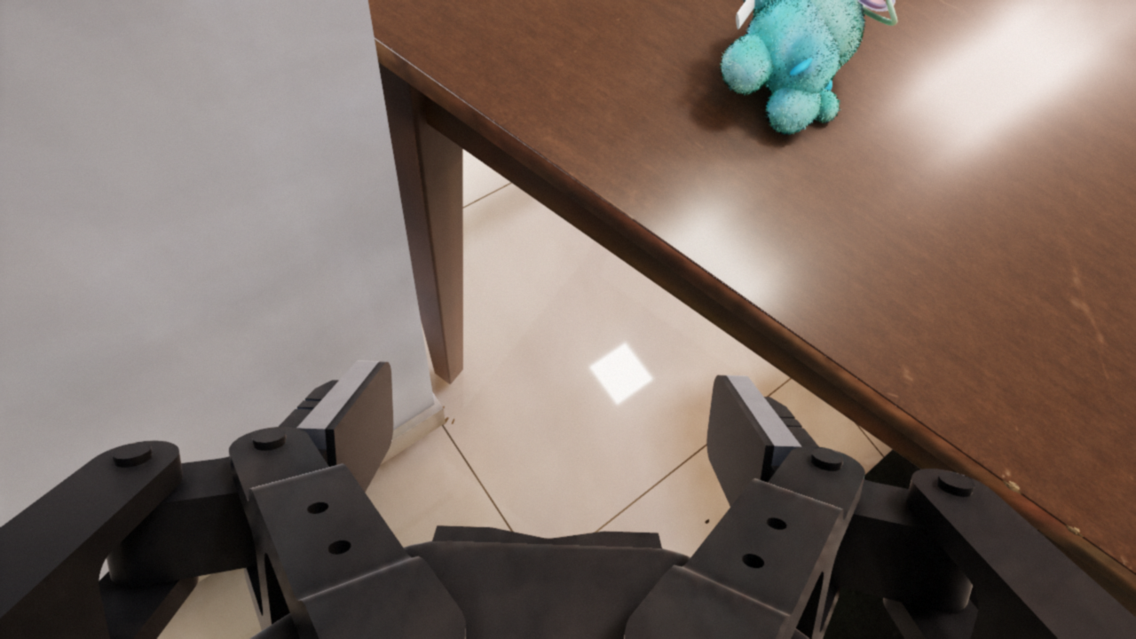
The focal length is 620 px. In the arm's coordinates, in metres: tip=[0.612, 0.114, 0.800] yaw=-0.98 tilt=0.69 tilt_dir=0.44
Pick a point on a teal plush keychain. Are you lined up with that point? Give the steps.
Teal plush keychain: at (798, 61)
Where the gripper would land, going straight down: (477, 538)
Error right in the image ≈ 0.135 m
Error up in the image ≈ 0.214 m
Image right, in the arm's axes = (cos(yaw), sin(yaw)) = (cos(-0.98), sin(-0.98)) = (0.557, -0.830)
Image up, in the arm's axes = (-sin(yaw), cos(yaw)) = (0.830, 0.557)
Move = error right * image right + error up * image up = 0.135 * (0.557, -0.830) + 0.214 * (0.830, 0.557) = (0.253, 0.007) m
New position = tip + move = (0.612, 0.114) + (0.253, 0.007) = (0.865, 0.121) m
Length of the move = sqrt(0.253^2 + 0.007^2) = 0.253 m
Lined up (within 0.02 m)? 0.253 >= 0.02, so no
